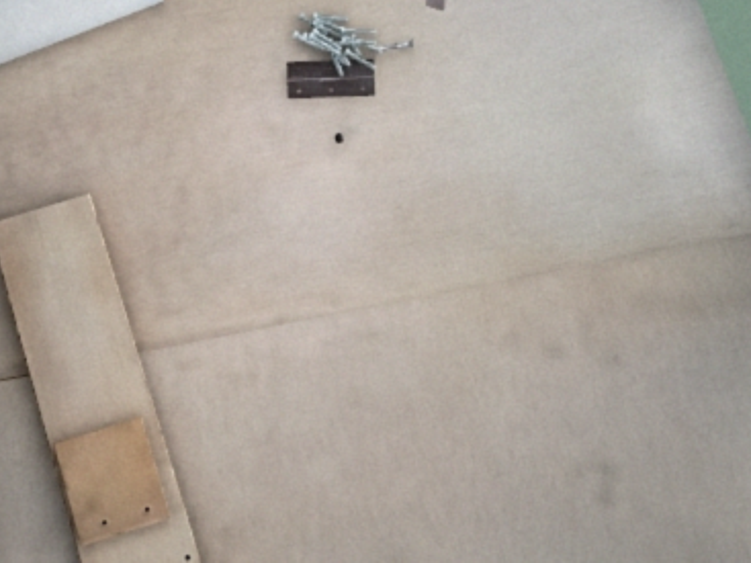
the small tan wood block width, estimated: 0.07 meters
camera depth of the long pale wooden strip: 1.34 meters
